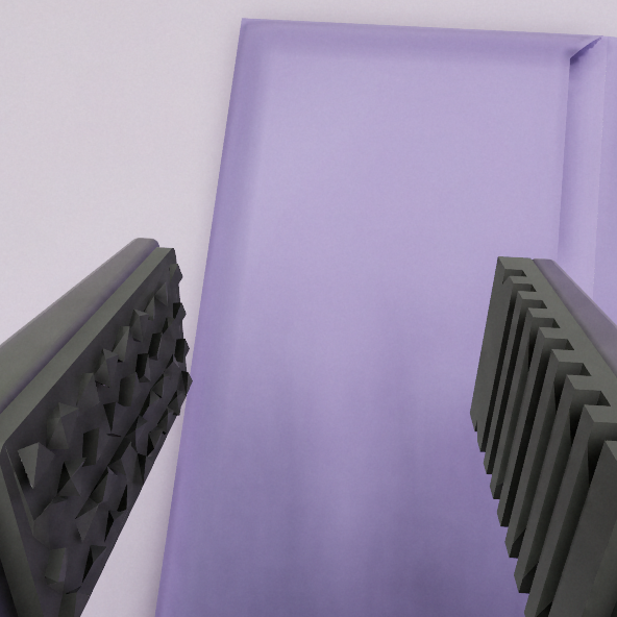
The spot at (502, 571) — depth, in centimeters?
Roughly 13.5 centimeters from the viewpoint.
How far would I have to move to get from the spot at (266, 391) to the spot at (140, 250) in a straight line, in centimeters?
8.7 centimeters
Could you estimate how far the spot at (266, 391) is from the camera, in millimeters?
Roughly 149 millimeters from the viewpoint.
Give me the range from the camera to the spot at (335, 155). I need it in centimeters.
The depth is 15.4 centimeters.
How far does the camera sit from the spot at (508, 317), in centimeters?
Looks like 6.2 centimeters.
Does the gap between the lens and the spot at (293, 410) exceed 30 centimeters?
No
